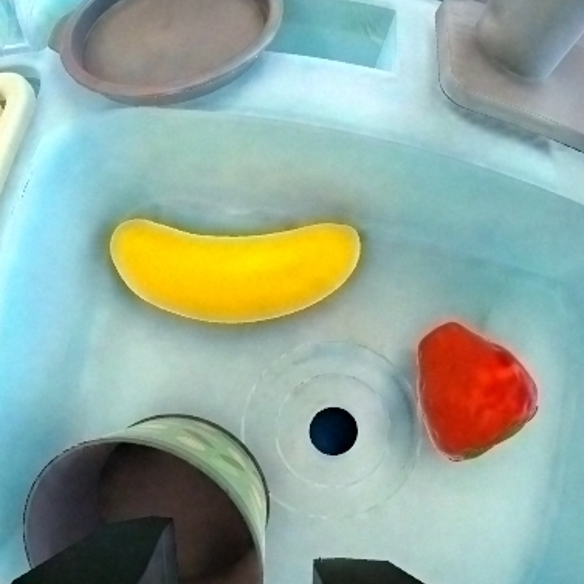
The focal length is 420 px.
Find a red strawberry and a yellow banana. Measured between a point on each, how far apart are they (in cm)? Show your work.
Red strawberry: pixel (473, 392), depth ≈ 11.0 cm
Yellow banana: pixel (223, 274), depth ≈ 12.2 cm
Offset across the image ≈ 8.1 cm
Depth offset = 12.2 − 11.0 = 1.2 cm
Distance = √(offset across the image² + depth offset²) = √(8.1² + 1.2²) = 8.2 cm
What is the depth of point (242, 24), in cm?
10.1
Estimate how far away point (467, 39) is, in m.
0.097
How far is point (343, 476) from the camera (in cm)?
14.5
